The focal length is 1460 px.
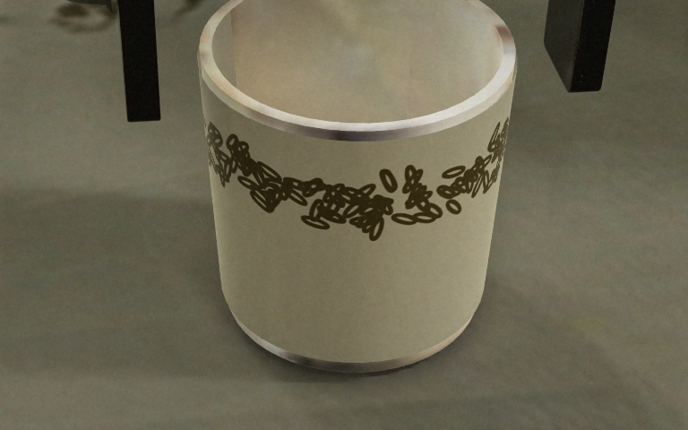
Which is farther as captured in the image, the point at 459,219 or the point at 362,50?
the point at 362,50

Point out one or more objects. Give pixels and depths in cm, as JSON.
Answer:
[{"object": "small floral cup", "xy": [299, 167], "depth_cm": 28.7}]

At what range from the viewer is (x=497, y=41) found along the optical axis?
1.019 ft

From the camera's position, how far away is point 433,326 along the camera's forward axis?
319 millimetres

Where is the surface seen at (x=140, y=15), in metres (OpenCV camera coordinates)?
(-0.039, -0.038, 0.280)

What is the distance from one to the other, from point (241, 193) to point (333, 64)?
0.054m

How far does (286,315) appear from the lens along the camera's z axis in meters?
0.314

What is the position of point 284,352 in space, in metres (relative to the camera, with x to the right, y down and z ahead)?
(-0.013, 0.030, 0.323)

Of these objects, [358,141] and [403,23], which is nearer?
[358,141]

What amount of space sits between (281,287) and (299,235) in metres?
0.017

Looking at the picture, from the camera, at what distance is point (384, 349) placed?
31.7cm

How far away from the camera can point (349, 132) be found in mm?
279

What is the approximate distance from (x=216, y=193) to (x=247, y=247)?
0.014m

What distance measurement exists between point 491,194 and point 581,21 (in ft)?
0.137

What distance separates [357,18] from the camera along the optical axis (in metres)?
0.336

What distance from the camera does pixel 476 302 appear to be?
0.330 metres

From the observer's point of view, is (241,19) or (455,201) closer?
(455,201)

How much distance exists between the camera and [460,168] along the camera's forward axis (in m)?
0.293
